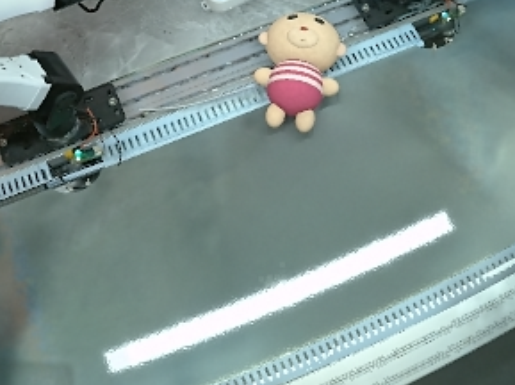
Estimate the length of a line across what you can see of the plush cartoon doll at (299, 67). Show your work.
True size ≈ 15.4 cm
Edge pixels: (293, 115), (307, 12)
Size in the image = √((307 - 293)² + (115 - 12)²) = 104 px
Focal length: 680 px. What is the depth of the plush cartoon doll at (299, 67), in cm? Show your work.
Depth = focal length · true size / size in the image = 680 · 15.4 / 104 = 100.7 cm
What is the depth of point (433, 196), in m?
0.932
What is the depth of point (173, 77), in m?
1.061
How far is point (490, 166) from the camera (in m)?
0.946
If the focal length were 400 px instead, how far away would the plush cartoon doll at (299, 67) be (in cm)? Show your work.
Depth = focal length · true size / size in the image = 400 · 15.4 / 104 = 59.2 cm
